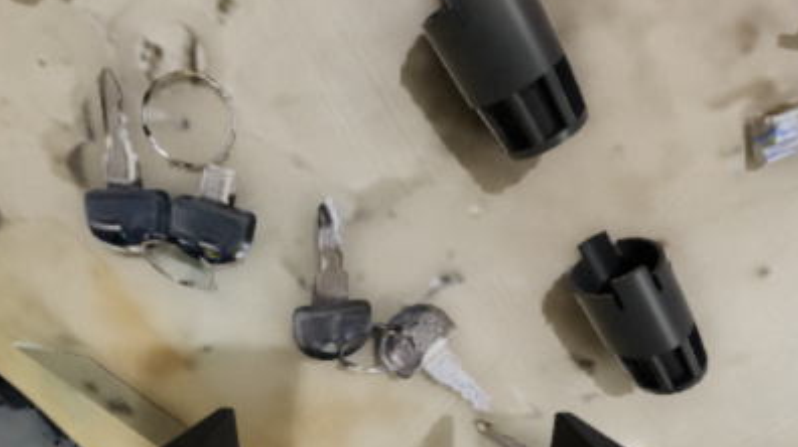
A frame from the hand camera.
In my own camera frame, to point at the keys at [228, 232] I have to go up.
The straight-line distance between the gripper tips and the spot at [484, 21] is 8.8 cm.
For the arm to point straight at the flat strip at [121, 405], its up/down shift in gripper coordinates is 3.6 cm down.
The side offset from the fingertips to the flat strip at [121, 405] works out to 8.9 cm to the left.
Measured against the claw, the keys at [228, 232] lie left.
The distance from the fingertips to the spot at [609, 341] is 6.9 cm.
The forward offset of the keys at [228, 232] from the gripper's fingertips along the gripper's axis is 4.5 cm.
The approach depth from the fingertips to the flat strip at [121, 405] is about 4.9 cm.
